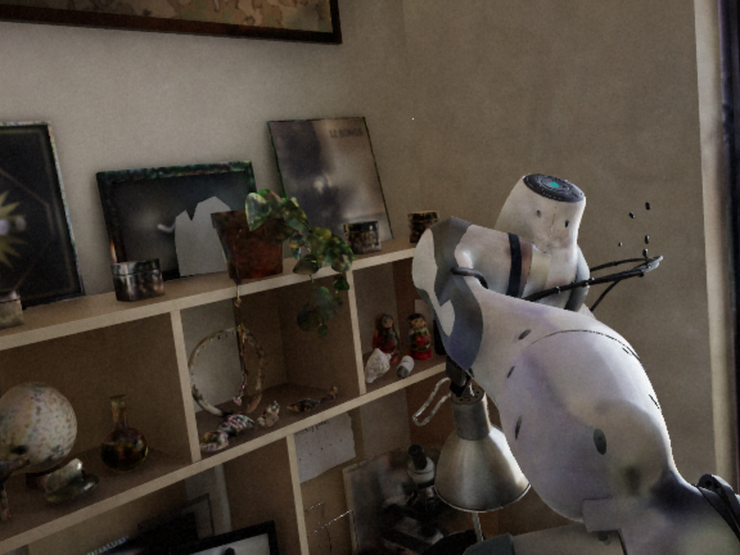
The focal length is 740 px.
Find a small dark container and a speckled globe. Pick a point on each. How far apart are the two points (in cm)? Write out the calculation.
Small dark container: pixel (138, 287), depth ≈ 120.0 cm
Speckled globe: pixel (39, 406), depth ≈ 113.6 cm
Offset across the image ≈ 22.6 cm
Depth offset = 120.0 − 113.6 = 6.4 cm
Straight-line distance = √(offset across the image² + depth offset²) = √(22.6² + 6.4²) = 23.5 cm
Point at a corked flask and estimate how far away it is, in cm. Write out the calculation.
Position in the image: (121, 442)
Opposite edges: (123, 394), (123, 472)
Size in pixels = 472 − 394 = 78 px
Physical size ≈ 12.5 cm
Distance = focal length × physical size ÷ size in pixels = 740 × 12.5 ÷ 78 = 118.6 cm
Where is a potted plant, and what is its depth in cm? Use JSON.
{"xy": [257, 235], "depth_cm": 132.1}
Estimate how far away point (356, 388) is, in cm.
149.6
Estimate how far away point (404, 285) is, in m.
1.89
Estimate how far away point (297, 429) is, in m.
1.37
